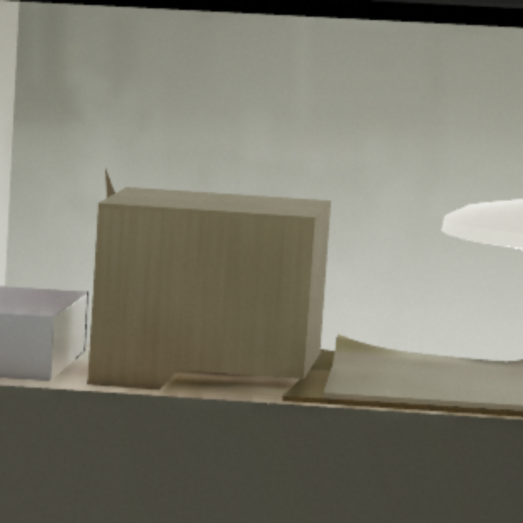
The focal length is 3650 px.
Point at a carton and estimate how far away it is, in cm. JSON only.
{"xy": [224, 293], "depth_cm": 398.3}
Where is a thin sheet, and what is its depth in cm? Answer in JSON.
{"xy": [450, 378], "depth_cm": 413.7}
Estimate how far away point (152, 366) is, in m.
4.009
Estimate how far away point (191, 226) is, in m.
3.977
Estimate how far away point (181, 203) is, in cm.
404.8
